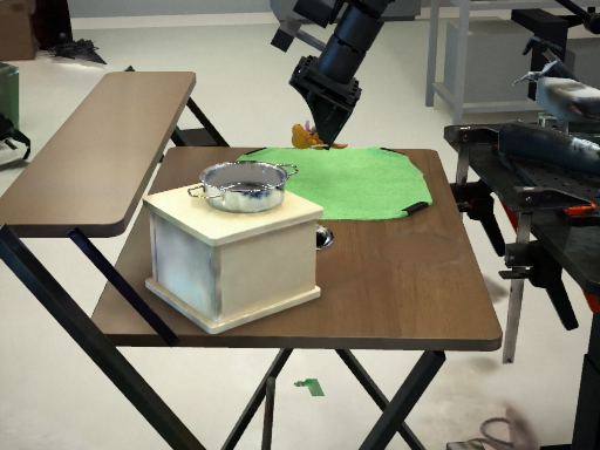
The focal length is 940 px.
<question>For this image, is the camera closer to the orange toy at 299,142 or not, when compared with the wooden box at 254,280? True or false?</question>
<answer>false</answer>
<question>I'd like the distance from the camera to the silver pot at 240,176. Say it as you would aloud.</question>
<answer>one thousand eighty-six millimetres</answer>
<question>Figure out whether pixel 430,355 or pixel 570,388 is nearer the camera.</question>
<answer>pixel 430,355</answer>
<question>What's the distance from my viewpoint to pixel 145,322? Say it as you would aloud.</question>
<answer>one thousand eighteen millimetres</answer>
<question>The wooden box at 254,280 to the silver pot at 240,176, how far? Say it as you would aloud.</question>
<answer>one hundred forty-two millimetres</answer>
